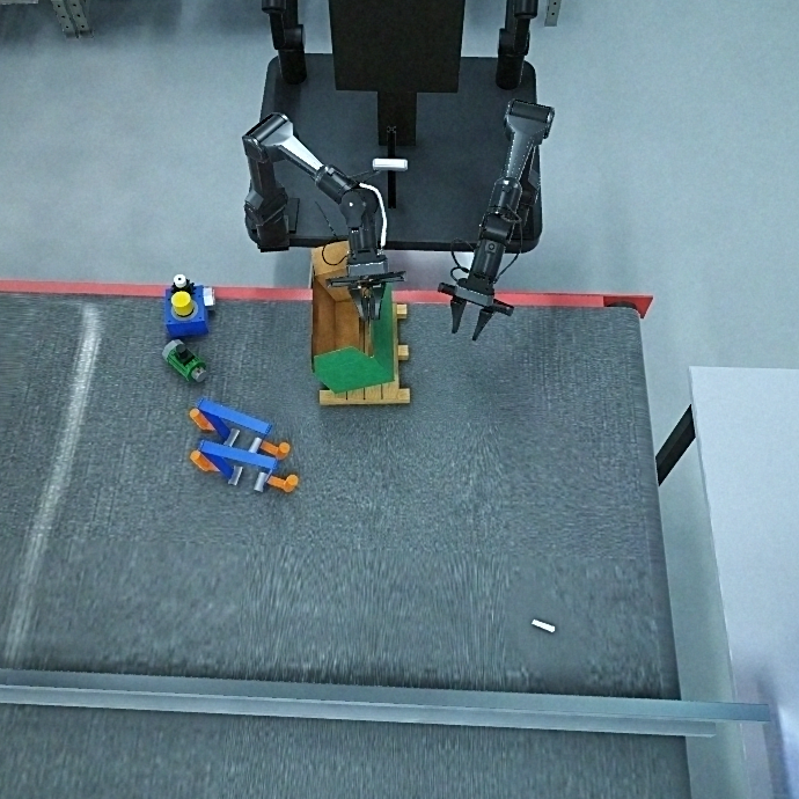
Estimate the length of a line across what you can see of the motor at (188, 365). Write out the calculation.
True size: about 11.3 cm
Edges: (166, 345), (203, 378)
Size in the image = sqrt((203 - 166)^2 + (378 - 345)^2) = 50 px
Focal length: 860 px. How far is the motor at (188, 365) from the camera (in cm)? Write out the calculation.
Distance = focal length * true size / size in the image = 860 * 11.3 / 50 = 194.4 cm
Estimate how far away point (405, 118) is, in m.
2.209
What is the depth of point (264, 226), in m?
2.062
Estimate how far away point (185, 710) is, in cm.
161.3
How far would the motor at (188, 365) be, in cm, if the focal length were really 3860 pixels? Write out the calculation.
Distance = focal length * true size / size in the image = 3860 * 11.3 / 50 = 872.4 cm
